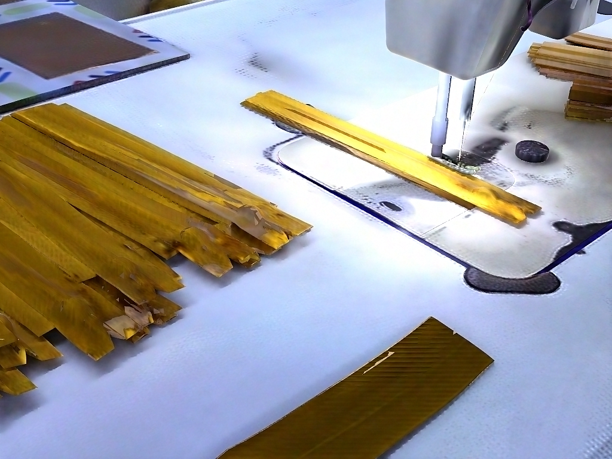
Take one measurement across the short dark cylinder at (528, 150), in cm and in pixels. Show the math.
Actual span ≈ 2.0 cm
Opposite edges: (515, 148), (548, 154)
Span in the image = √((548 - 515)² + (154 - 148)²) = 34 px
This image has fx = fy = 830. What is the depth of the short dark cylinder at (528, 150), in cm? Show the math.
Depth = focal length · actual span / span in the image = 830 · 2.0 / 34 = 48.8 cm
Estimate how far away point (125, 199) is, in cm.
44.2
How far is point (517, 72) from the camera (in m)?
0.626
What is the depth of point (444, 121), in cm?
48.2
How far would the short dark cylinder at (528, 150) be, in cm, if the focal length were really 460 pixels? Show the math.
Depth = focal length · actual span / span in the image = 460 · 2.0 / 34 = 27.1 cm
